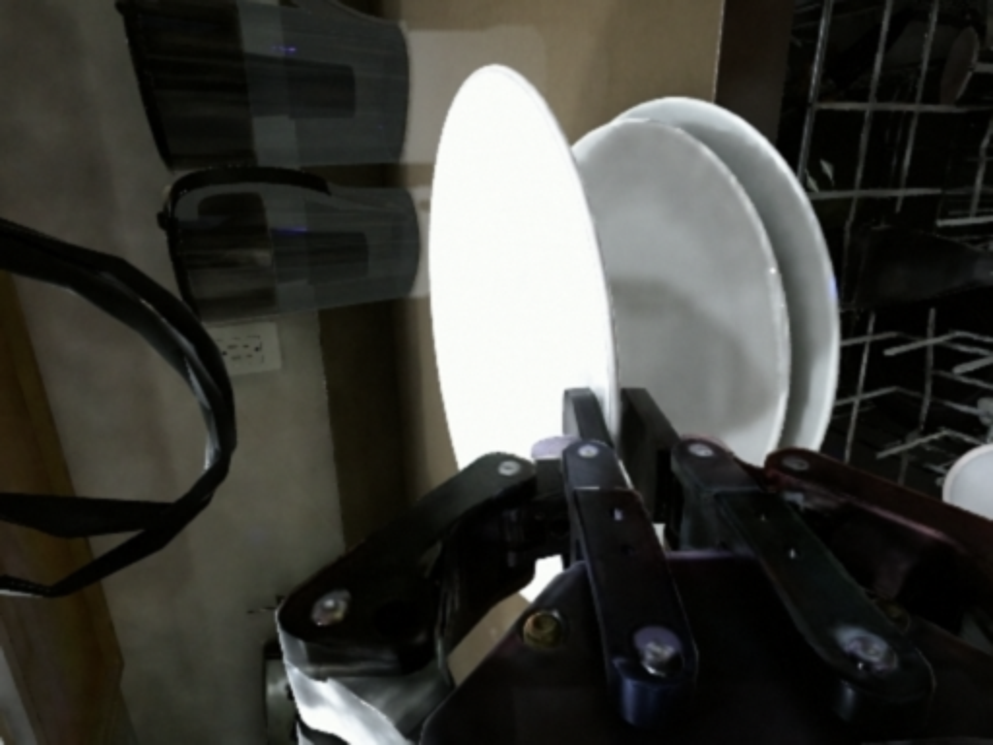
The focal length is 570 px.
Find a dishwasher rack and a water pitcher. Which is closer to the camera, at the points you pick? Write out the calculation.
Dishwasher rack: at (910, 264), depth ≈ 44.2 cm
Water pitcher: at (239, 214), depth ≈ 58.5 cm
Compare the depths: 44.2 < 58.5
Answer: dishwasher rack
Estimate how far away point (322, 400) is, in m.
0.865
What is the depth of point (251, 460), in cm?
84.9
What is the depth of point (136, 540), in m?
0.084
